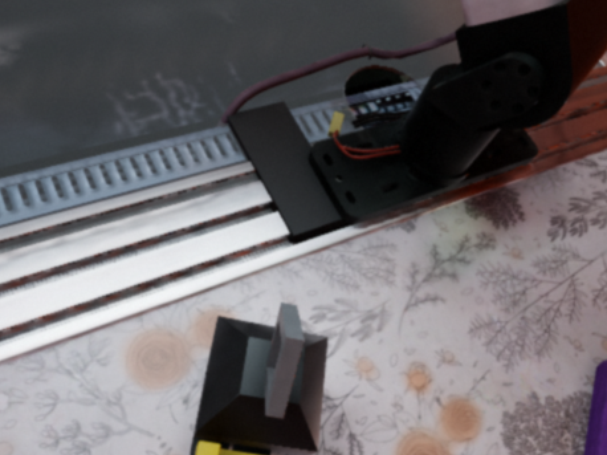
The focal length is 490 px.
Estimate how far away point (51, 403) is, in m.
0.287
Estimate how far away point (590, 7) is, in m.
0.272
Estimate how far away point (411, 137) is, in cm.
37.5
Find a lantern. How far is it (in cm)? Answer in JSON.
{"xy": [249, 401], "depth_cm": 20.8}
